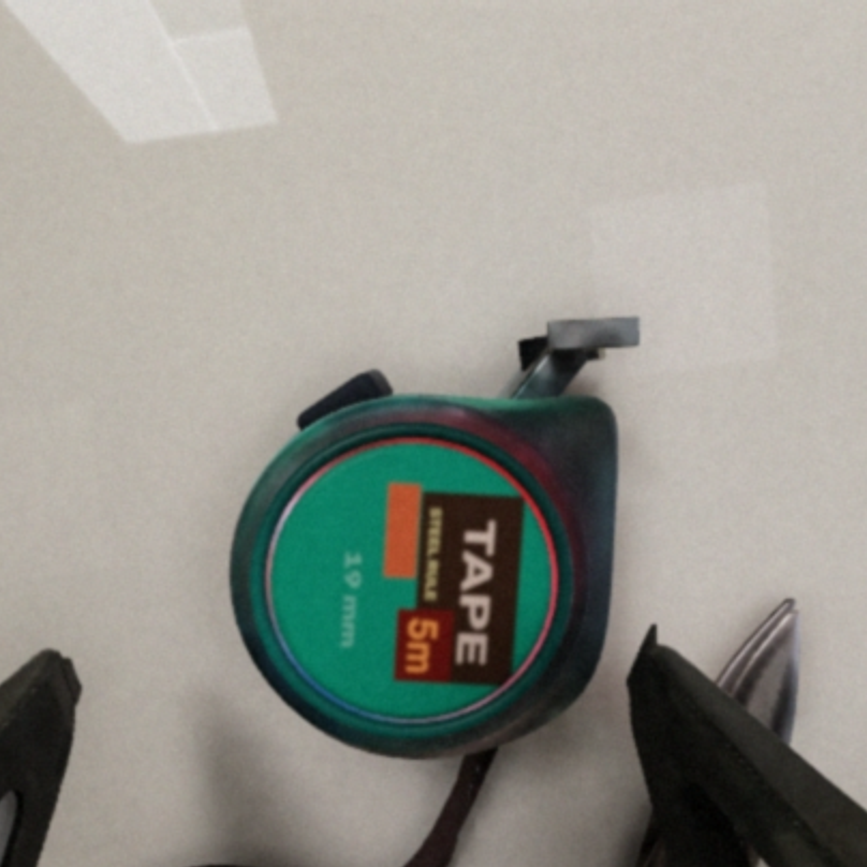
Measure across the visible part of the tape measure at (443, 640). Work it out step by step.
Actual size ≈ 6.3 cm
Opposite edges: (229, 575), (587, 684)
Size in pixels = sqrt((587 - 229)^2 + (684 - 575)^2) = 374 px
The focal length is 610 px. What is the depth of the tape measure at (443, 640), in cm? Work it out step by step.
Distance from the camera = focal length * actual size / size in pixels = 610 * 6.3 / 374 = 10.3 cm
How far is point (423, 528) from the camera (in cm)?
9.7
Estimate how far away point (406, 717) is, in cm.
10.0
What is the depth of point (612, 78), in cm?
13.3
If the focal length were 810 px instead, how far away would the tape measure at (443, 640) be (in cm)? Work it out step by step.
Distance from the camera = focal length * actual size / size in pixels = 810 * 6.3 / 374 = 13.6 cm
